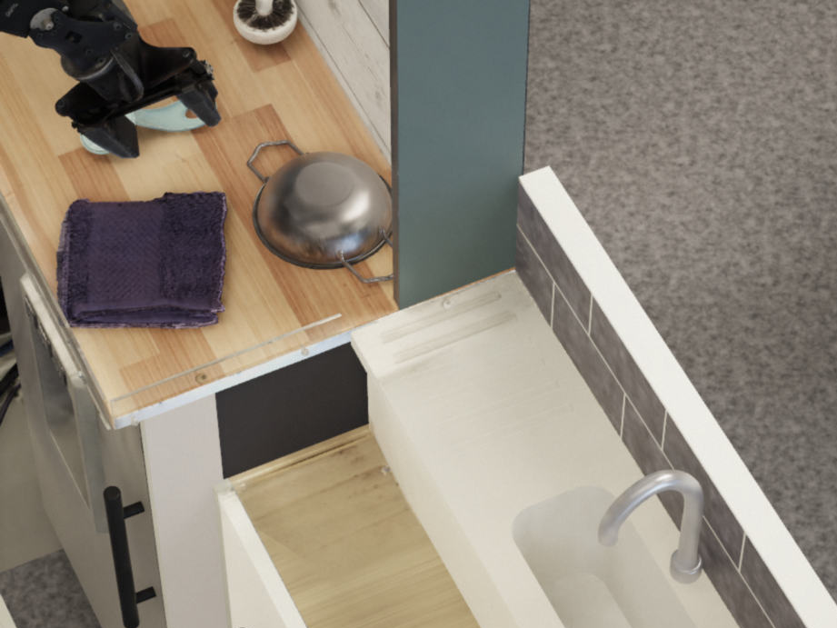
### What's the purple rag @ (169, 240)'s width?
A: 0.4 feet B: 0.6 feet C: 1.0 feet
A

### Looking at this photo, what's the depth of the silver metal wok @ (326, 225)?
A: 3.2 feet B: 6.5 feet
B

### What is the depth value of the purple rag @ (169, 240)?
A: 1.9 feet B: 4.3 feet C: 2.8 feet D: 6.6 feet
D

